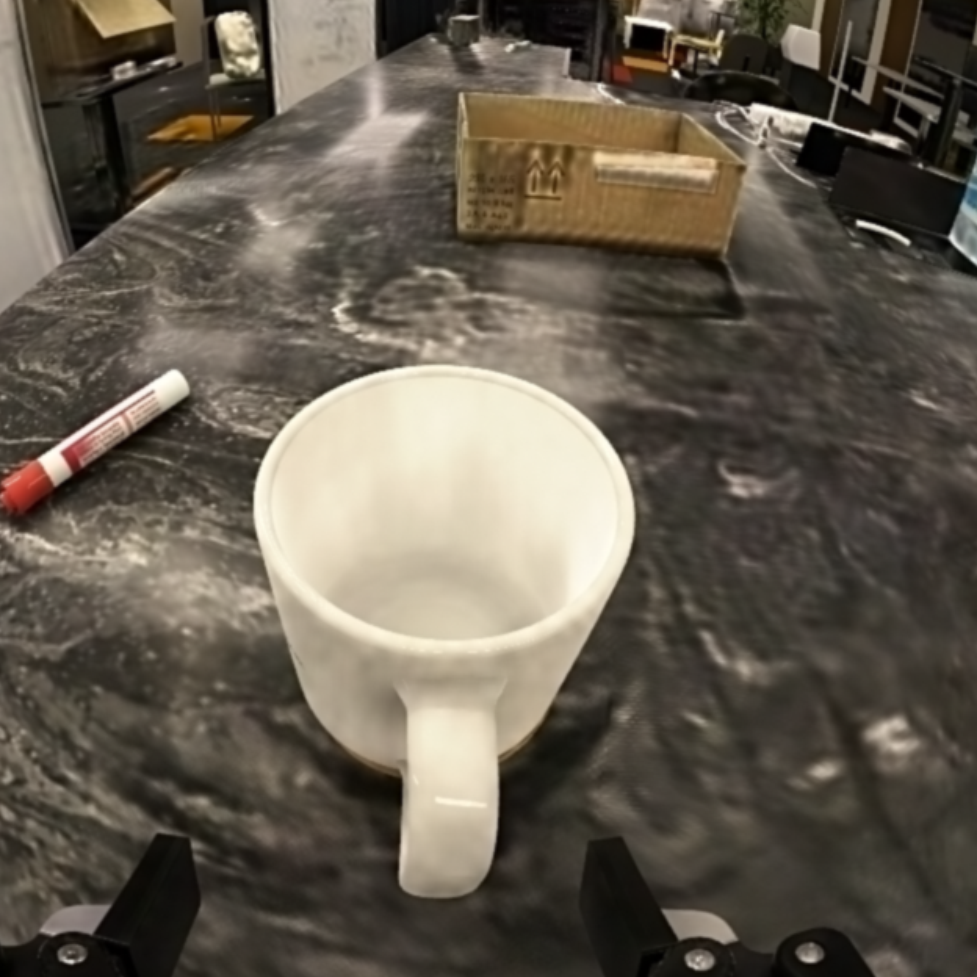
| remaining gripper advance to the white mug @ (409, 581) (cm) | 10 |
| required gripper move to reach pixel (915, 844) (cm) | 20 right; 7 down; 2 forward |
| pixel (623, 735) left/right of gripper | right |
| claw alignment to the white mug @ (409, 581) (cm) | 1 right; 4 up |
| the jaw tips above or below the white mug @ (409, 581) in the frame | below |
